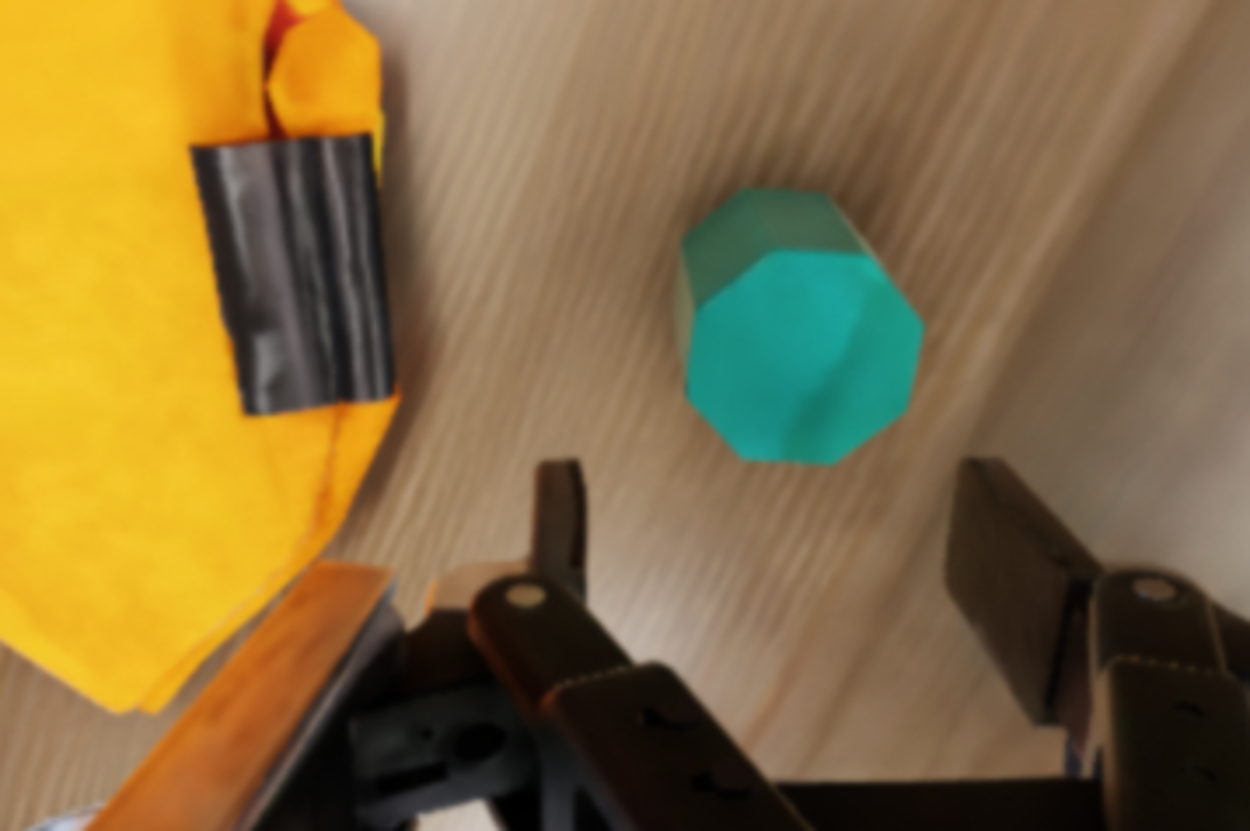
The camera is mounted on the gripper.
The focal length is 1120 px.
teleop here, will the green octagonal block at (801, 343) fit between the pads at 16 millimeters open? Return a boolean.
False
